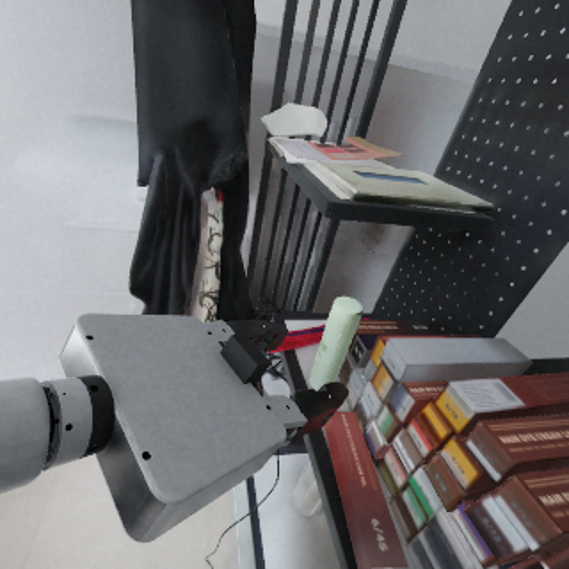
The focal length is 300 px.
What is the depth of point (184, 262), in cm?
90.7
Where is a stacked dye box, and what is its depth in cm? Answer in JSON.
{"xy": [416, 479], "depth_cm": 36.0}
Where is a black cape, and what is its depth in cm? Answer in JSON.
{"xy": [189, 89], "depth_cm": 69.4}
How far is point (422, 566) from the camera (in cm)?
34.6
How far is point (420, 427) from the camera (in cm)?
36.3
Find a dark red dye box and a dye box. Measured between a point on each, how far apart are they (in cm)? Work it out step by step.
Dark red dye box: at (377, 528), depth ≈ 35.3 cm
Dye box: at (415, 361), depth ≈ 37.8 cm
Difference in the image plane ≈ 19.6 cm
Depth difference = 37.8 - 35.3 = 2.5 cm
Distance = sqrt(difference in the image plane^2 + depth difference^2) = sqrt(19.6^2 + 2.5^2) = 19.8 cm
